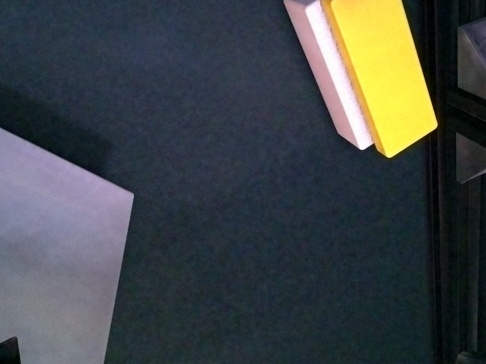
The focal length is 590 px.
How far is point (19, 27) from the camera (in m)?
0.211
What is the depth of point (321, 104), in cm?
26.5
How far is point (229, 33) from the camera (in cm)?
23.7
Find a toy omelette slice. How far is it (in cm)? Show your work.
Location: (411, 116)
Edge pixels: (350, 77), (416, 52)
Size in the image = sqrt((416 - 350)^2 + (77 - 52)^2) = 71 px
True size ≈ 2.7 cm
Depth = focal length * true size / size in the image = 590 * 2.7 / 71 = 22.4 cm
